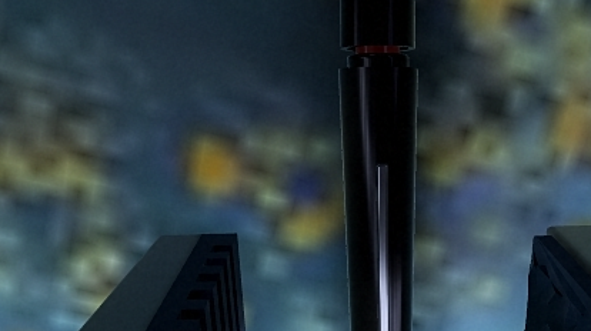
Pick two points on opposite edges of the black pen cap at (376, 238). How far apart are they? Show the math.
Actual span ~ 1.1 cm
Endpoints: (345, 238), (413, 238)
Apparent span = 413 - 345 = 68 px
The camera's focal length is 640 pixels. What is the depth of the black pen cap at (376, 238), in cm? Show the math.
Depth = focal length * actual span / apparent span = 640 * 1.1 / 68 = 10.4 cm
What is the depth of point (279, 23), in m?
0.104
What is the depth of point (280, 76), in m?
0.105
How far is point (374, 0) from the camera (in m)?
0.092
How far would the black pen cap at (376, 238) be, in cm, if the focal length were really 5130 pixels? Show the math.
Depth = focal length * actual span / apparent span = 5130 * 1.1 / 68 = 83.0 cm
